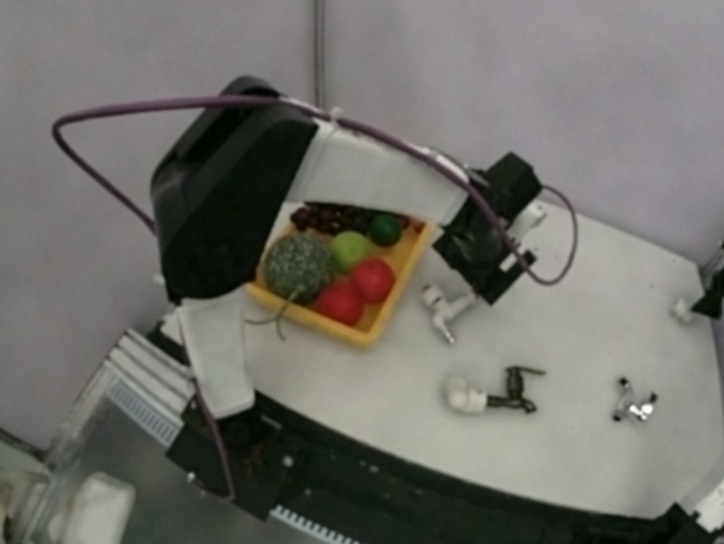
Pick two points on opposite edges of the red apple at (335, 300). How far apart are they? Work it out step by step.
Physical size: about 7.3 cm
Endpoints: (320, 294), (363, 312)
Apparent size = sqrt((363 - 320)^2 + (312 - 294)^2) = 47 px
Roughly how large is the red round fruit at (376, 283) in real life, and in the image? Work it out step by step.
Physical size: about 7.1 cm
Endpoints: (357, 264), (389, 296)
Apparent size = sqrt((389 - 357)^2 + (296 - 264)^2) = 45 px
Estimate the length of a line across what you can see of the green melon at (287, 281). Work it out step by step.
Physical size: about 10.1 cm
Endpoints: (261, 269), (318, 297)
Apparent size = sqrt((318 - 261)^2 + (297 - 269)^2) = 64 px
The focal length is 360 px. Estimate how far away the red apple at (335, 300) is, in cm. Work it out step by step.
Depth = focal length * physical size / apparent size = 360 * 7.3 / 47 = 55.9 cm
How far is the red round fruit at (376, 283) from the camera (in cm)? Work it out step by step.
Depth = focal length * physical size / apparent size = 360 * 7.1 / 45 = 56.8 cm
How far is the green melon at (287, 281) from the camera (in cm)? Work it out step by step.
Depth = focal length * physical size / apparent size = 360 * 10.1 / 64 = 56.8 cm
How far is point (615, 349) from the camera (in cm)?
59.1
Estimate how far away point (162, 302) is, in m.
0.623
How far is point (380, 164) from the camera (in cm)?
24.5
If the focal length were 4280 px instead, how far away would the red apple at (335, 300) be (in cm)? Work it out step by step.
Depth = focal length * physical size / apparent size = 4280 * 7.3 / 47 = 664.8 cm
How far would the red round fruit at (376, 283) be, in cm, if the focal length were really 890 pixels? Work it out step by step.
Depth = focal length * physical size / apparent size = 890 * 7.1 / 45 = 140.4 cm
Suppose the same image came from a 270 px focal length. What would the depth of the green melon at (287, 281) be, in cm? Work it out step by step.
Depth = focal length * physical size / apparent size = 270 * 10.1 / 64 = 42.6 cm
